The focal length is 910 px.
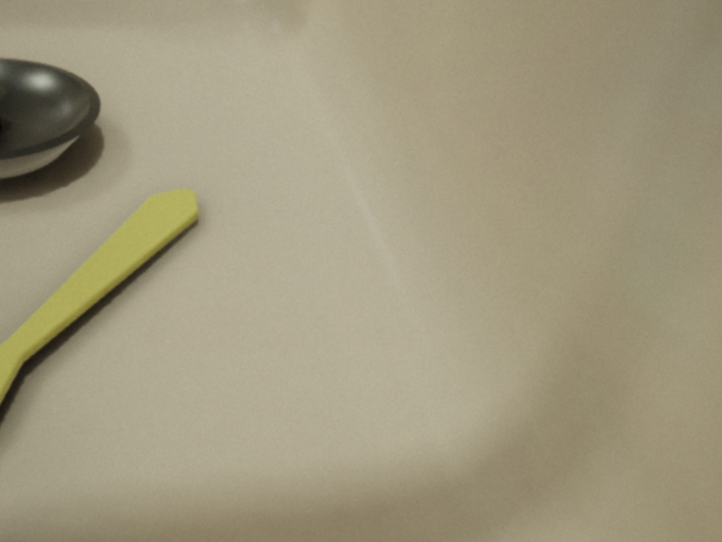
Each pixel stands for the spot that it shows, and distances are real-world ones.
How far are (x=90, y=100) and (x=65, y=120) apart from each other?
1.4cm

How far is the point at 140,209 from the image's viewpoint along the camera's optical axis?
33.0cm

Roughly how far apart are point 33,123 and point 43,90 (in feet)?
0.078

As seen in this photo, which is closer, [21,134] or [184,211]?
[184,211]

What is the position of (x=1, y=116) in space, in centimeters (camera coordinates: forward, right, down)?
(36.9, -14.6, -6.3)

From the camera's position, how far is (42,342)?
0.885 ft

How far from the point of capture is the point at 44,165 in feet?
1.160

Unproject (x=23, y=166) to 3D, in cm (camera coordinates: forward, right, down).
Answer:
(34.0, -12.7, -3.9)

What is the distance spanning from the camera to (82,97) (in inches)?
14.64

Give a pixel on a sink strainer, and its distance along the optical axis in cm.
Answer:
(23, 100), 37.9 cm

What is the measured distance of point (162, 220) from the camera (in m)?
0.326

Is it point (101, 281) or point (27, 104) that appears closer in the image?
point (101, 281)

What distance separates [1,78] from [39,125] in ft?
0.123

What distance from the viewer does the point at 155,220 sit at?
0.326 m

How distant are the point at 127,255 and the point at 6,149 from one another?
0.265 feet

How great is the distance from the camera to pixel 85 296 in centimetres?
28.7

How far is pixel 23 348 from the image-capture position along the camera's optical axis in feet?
0.867
